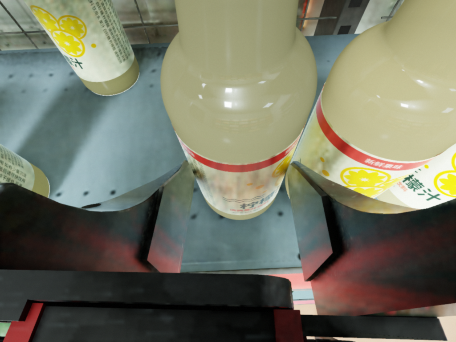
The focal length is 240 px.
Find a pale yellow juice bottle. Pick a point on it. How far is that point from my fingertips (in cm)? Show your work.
Where the fingertips would meet: at (239, 159), depth: about 14.2 cm
Pale yellow juice bottle: at (95, 24), depth: about 20.6 cm
Ahead = object depth - fingertip depth = 20.6 - 14.2 = 6.4 cm
Right of the fingertips: about -12.0 cm
Down from the fingertips: about -11.9 cm
Distance = sqrt(ahead^2 + right^2 + down^2) = sqrt(6.4^2 + (-12.0)^2 + (-11.9)^2) = 18.1 cm
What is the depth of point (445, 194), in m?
0.15
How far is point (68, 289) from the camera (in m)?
0.03
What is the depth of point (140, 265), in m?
0.08
